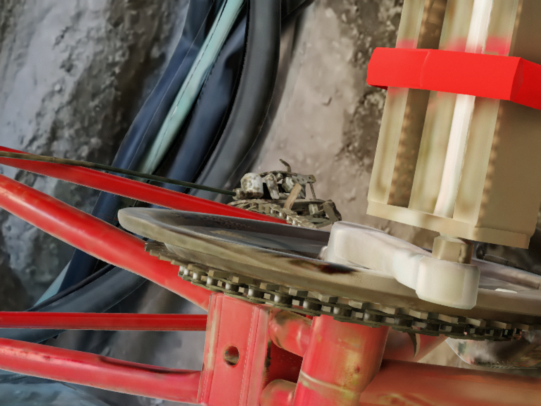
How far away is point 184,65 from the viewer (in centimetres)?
163.1

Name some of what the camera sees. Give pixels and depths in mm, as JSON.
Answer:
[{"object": "thin wire", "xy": [101, 166], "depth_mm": 1026}, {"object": "red ribbon", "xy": [485, 68], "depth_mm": 478}, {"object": "bundled tubes", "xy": [146, 146], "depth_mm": 1642}, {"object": "dark grey tyre", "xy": [245, 112], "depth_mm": 1581}]

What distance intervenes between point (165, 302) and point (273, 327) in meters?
1.01

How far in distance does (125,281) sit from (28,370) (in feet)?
2.55

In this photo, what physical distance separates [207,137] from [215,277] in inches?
39.78

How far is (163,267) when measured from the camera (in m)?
0.75

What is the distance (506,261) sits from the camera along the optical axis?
4.319 ft

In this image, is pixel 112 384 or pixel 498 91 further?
pixel 112 384

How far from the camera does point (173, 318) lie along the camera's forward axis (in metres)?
1.04

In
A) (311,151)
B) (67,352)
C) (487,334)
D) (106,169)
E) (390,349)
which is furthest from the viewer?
(311,151)

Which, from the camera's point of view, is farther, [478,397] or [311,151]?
[311,151]

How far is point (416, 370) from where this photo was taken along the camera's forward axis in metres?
0.68

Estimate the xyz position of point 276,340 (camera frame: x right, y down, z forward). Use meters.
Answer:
(0.003, 0.064, 0.691)

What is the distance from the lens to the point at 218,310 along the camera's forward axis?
71.2 cm

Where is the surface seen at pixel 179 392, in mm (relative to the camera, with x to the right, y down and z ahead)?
(-45, 94, 733)

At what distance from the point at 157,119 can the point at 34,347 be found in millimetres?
844

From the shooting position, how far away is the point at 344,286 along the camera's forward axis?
1.915 ft

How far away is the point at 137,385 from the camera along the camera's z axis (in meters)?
0.75
